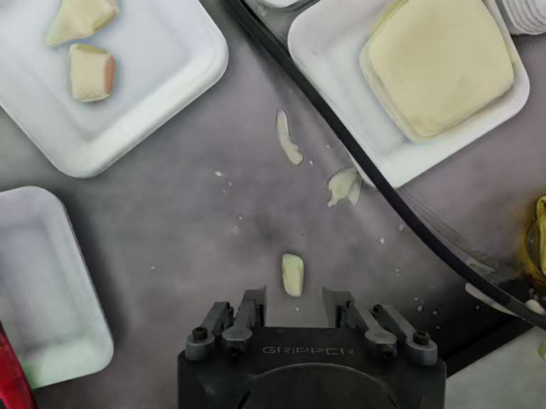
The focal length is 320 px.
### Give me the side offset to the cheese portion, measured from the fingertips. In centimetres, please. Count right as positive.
9.9

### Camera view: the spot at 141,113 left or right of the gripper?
left

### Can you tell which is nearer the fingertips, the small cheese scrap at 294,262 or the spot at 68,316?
small cheese scrap at 294,262

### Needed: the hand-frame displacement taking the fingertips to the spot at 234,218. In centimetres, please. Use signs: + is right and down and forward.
[-4.8, -4.6, 3.5]

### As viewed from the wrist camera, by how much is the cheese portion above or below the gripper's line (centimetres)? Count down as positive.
-17.4

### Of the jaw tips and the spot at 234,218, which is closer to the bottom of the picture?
the jaw tips

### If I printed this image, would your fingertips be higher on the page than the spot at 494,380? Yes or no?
yes

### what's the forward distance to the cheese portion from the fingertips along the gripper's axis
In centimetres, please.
1.3

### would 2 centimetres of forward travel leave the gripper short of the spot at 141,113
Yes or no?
no

